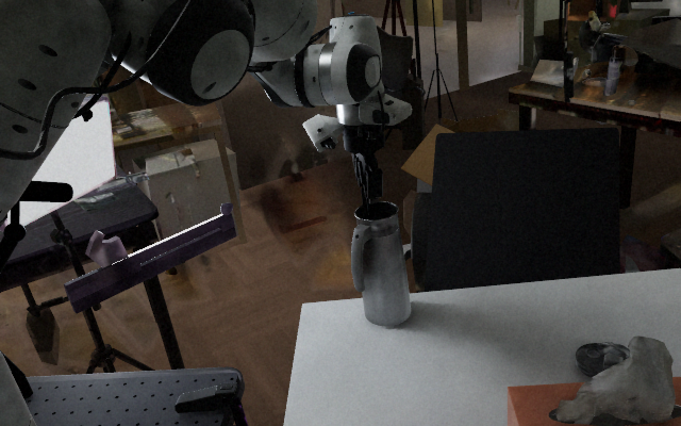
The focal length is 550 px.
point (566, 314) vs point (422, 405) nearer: point (422, 405)
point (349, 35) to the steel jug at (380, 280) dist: 44.5 centimetres
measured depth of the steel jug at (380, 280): 103.6 centimetres
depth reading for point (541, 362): 93.5 centimetres
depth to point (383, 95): 95.2 centimetres
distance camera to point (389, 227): 100.1 centimetres
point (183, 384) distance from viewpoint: 87.7 centimetres
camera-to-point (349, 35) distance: 85.7 centimetres
